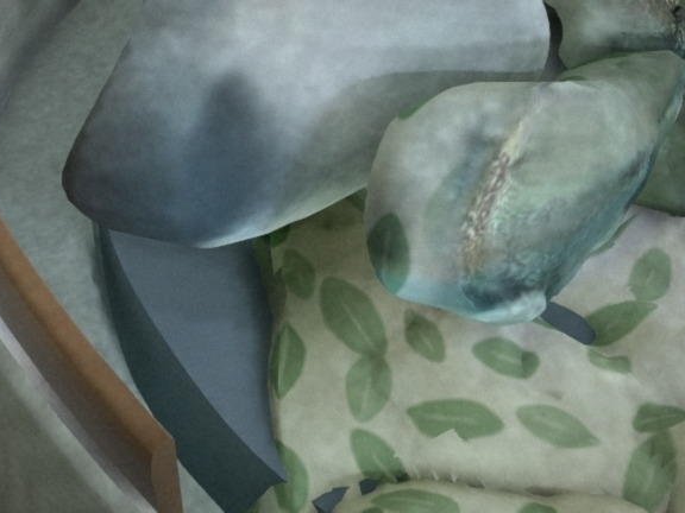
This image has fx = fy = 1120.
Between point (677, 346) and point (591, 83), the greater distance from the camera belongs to point (677, 346).
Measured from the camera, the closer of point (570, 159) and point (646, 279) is point (570, 159).
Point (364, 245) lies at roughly 26.7 centimetres from the camera.
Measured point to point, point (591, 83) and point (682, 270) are 8.2 centimetres apart.
